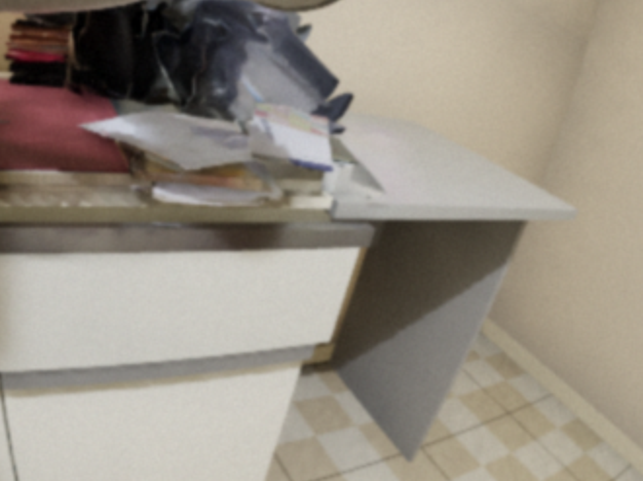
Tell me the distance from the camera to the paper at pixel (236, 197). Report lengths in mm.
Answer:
573 mm
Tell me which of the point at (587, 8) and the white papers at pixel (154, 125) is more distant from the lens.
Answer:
the point at (587, 8)
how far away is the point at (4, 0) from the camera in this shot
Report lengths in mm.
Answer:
336 mm
